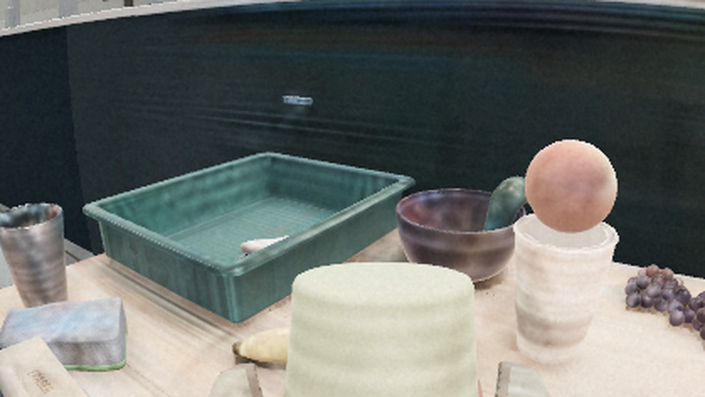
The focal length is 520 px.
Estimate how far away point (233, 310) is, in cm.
45.0
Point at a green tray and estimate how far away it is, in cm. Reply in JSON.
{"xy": [212, 202], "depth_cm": 73.1}
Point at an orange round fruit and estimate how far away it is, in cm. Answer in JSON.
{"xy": [571, 174], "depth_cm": 35.3}
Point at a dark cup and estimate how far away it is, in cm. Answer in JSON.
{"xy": [37, 269], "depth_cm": 42.6}
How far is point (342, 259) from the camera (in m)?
0.580
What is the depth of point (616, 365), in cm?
38.3
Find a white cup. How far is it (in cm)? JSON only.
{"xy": [549, 335], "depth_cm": 38.3}
